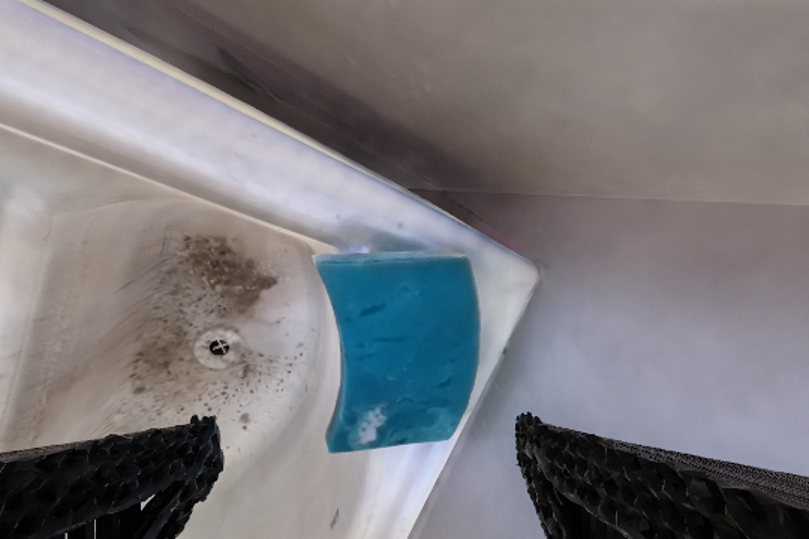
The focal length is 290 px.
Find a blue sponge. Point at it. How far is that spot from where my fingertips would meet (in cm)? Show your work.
Where the fingertips would meet: pixel (371, 441), depth ≈ 9.2 cm
Blue sponge: pixel (429, 307), depth ≈ 14.5 cm
Ahead = object depth - fingertip depth = 14.5 - 9.2 = 5.3 cm
Right of the fingertips ≈ 2.2 cm
Down from the fingertips ≈ -3.5 cm
Straight-line distance = √(ahead² + right² + down²) = √(5.3² + 2.2² + (-3.5)²) = 6.7 cm
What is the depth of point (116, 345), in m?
0.297
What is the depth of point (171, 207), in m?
0.272
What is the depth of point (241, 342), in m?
0.396
